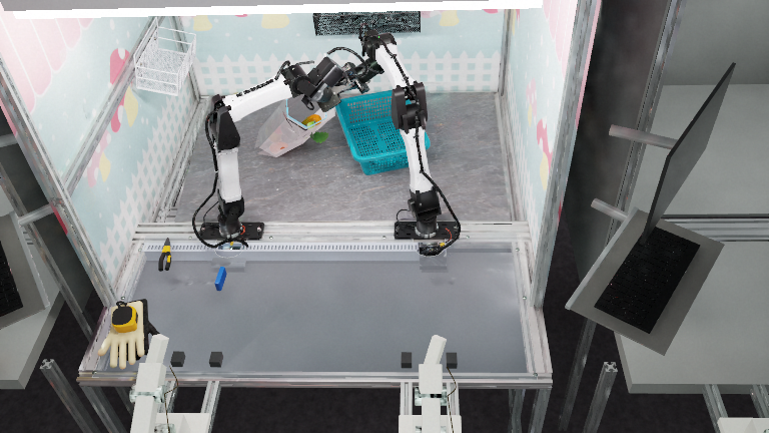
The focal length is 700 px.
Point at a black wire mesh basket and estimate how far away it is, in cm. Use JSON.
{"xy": [400, 26], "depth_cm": 241.0}
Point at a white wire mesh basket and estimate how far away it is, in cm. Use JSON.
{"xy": [186, 63], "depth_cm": 224.8}
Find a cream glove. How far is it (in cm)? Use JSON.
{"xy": [114, 339], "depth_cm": 188.1}
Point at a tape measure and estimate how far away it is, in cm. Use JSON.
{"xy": [124, 314], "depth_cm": 190.5}
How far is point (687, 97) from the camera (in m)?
2.615
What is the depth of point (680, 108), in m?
2.569
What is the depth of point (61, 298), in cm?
207.6
